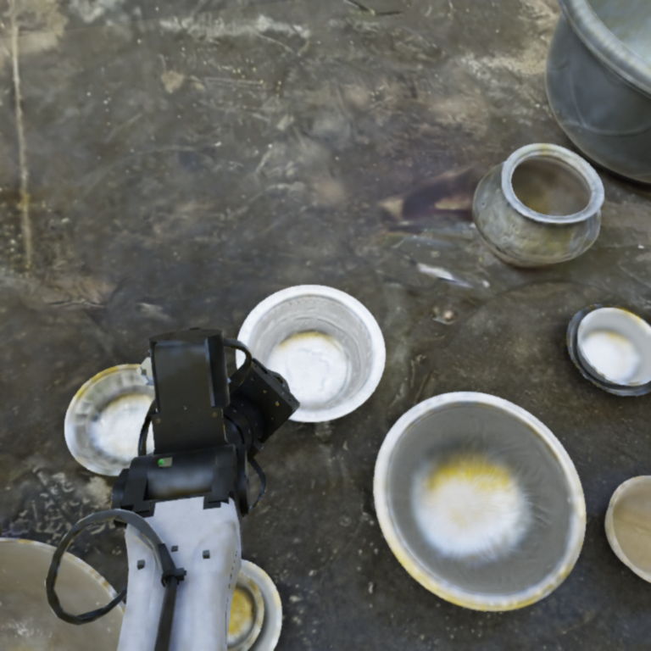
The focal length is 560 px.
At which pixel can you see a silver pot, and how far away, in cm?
(530, 210), 70.6 cm

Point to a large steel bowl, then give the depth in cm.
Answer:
(450, 480), 66.0 cm

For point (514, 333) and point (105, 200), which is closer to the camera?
point (514, 333)

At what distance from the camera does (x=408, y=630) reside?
0.589 meters

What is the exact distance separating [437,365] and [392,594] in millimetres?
279

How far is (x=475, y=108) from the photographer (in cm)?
94.8

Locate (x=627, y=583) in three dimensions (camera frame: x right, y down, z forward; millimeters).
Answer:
(338, 288, 625)

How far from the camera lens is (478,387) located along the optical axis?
2.357ft

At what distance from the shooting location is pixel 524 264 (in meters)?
0.810

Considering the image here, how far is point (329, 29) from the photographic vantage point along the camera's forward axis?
1014 millimetres

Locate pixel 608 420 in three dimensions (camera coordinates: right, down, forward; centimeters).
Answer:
(35.9, 12.1, 71.0)

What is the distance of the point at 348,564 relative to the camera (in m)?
0.614

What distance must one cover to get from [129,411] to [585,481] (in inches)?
21.84

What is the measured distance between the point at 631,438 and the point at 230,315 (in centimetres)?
53.5

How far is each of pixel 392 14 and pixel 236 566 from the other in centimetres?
103.1

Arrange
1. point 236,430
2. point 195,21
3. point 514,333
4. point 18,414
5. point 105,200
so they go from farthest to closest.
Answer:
point 195,21
point 105,200
point 514,333
point 18,414
point 236,430

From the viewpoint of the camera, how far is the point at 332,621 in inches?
23.14

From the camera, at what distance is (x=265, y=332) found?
693mm

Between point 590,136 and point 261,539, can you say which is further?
point 590,136
